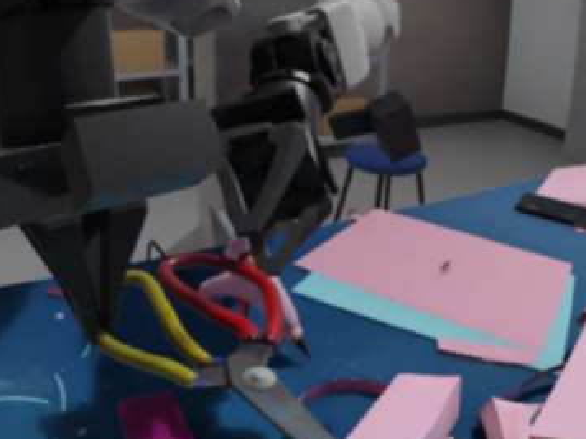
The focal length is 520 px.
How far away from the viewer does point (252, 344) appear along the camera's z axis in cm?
24.1

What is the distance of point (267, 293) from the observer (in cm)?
28.0

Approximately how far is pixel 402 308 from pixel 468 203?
0.341 meters

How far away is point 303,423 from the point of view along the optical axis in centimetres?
19.6

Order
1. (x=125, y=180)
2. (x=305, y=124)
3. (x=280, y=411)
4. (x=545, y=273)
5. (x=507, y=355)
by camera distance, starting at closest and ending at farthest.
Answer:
(x=125, y=180) → (x=280, y=411) → (x=305, y=124) → (x=507, y=355) → (x=545, y=273)

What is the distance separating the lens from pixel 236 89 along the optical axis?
0.801 metres

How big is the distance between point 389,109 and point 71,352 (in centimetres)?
35.9

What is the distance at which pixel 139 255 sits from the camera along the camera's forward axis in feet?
6.947

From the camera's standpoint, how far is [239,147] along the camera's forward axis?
0.347 metres

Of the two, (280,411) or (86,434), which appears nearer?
(280,411)

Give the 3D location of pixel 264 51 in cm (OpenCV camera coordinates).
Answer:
(-2.5, -15.0, 45.0)

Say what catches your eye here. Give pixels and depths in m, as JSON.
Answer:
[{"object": "small pink paper scrap", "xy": [471, 351], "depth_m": 0.471}, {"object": "magenta block", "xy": [160, 431], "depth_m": 0.342}, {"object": "large pink paper sheet", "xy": [532, 298], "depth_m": 0.555}]

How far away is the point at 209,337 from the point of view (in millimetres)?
493

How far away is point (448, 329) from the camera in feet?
1.667

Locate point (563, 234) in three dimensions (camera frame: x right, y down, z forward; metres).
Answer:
(0.407, 0.027, 0.714)

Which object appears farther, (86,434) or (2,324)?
(2,324)

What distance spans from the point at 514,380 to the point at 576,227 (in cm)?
39.9

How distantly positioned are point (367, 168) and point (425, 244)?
1.207 meters
